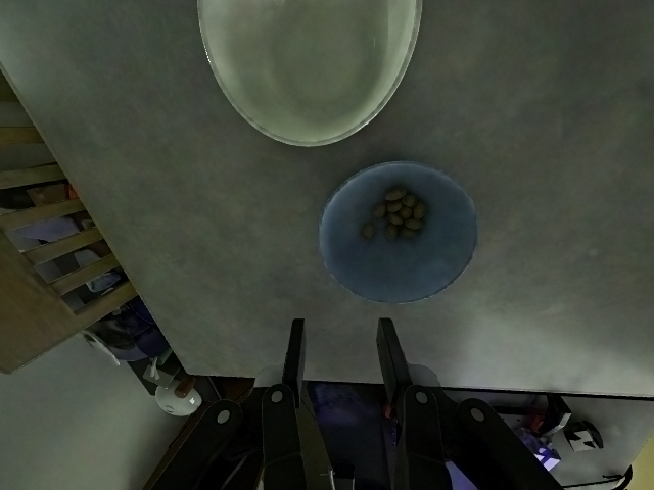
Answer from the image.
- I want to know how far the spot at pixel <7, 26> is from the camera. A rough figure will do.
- 11in
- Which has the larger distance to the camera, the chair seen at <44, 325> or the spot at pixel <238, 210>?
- the chair seen at <44, 325>
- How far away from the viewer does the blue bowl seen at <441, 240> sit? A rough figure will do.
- 10in
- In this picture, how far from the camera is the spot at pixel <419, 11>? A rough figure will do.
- 6in
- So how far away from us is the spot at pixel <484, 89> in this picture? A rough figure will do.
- 9in
